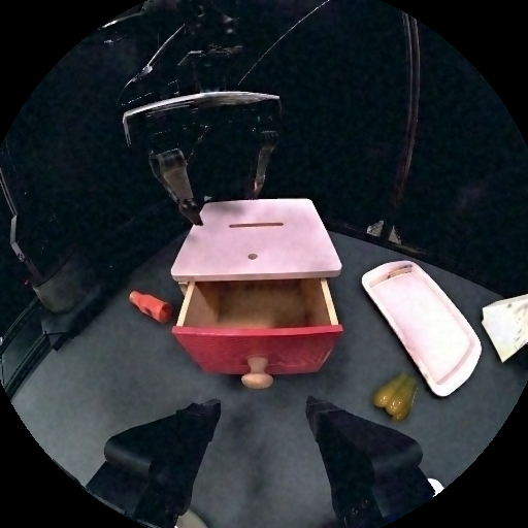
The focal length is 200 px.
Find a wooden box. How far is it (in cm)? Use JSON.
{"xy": [245, 268], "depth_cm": 16.1}
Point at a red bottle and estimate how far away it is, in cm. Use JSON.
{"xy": [145, 303], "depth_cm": 23.7}
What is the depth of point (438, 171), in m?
0.227
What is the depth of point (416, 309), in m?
0.235
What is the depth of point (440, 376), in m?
0.152
